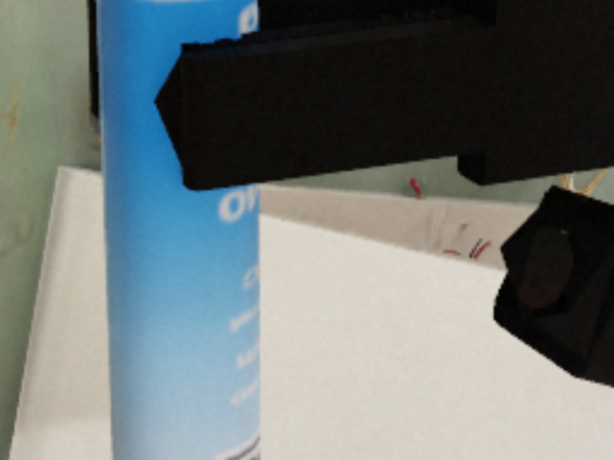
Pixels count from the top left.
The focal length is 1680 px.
Operator: Distance from the point at column 605, row 239 to the solder wire tube at column 169, row 372?
Robot: 6.8 centimeters
Operator: Which is the closer of the two, the point at column 605, row 239 or the point at column 107, row 99?
Robot: the point at column 107, row 99
Operator: Tell me the distance between the camera and the solder wire tube at column 169, row 372.
Robot: 20.9 centimeters
Operator: From where this photo was taken, how far away is the point at column 461, row 405?
Robot: 59.3 centimeters
